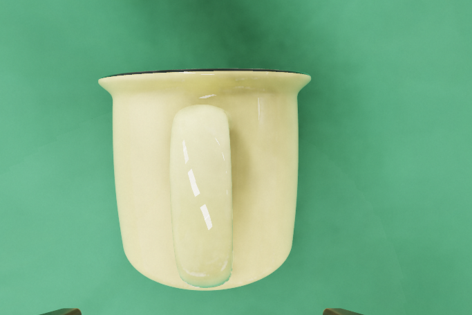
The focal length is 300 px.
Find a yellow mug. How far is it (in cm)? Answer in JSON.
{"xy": [204, 128], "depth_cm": 7.9}
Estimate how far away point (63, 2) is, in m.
0.19
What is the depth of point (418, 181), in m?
0.20
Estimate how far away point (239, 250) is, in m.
0.12
